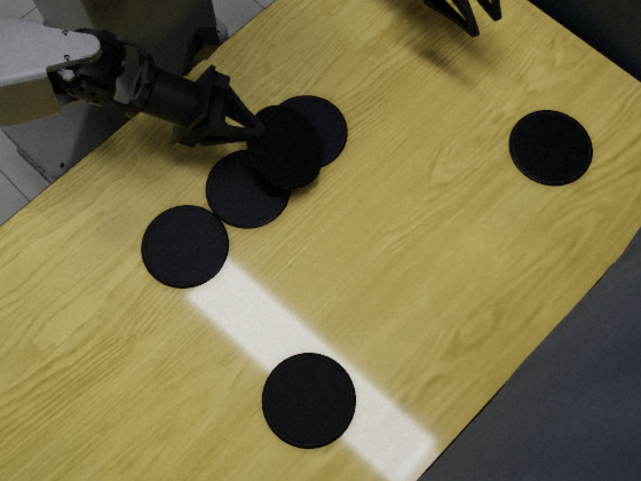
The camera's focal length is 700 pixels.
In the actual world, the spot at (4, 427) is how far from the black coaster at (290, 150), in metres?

roughly 0.488 m

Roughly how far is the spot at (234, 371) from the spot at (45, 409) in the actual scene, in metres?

roughly 0.231 m

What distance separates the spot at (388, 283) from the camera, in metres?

roughly 0.897 m

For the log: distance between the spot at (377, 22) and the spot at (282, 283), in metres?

roughly 0.417 m

